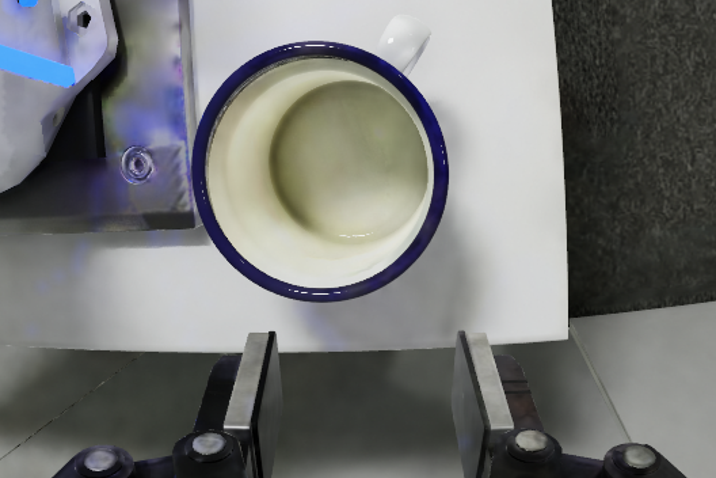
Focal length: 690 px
### The white mug: how wide? Reply in plain English.
Width-wise, the white mug comes in at 92 mm.

### please estimate depth for the white mug
Reply in plain English.
From the viewpoint of this photo, the white mug is 325 mm away.

